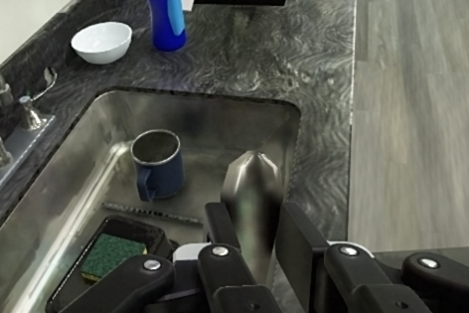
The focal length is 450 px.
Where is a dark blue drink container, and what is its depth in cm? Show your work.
Location: (163, 152)
Edges: (152, 130), (164, 197)
Apparent size = sqrt((164 - 152)^2 + (197 - 130)^2) = 68 px
Actual size: about 12.6 cm
Distance = focal length * actual size / apparent size = 450 * 12.6 / 68 = 83.4 cm
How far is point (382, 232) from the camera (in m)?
1.489
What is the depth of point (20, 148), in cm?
76.3
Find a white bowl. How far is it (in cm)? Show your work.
Location: (97, 41)
Edges: (71, 42), (130, 42)
Apparent size = 130 - 71 = 59 px
Actual size: about 12.9 cm
Distance = focal length * actual size / apparent size = 450 * 12.9 / 59 = 98.4 cm
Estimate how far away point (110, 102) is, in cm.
92.3
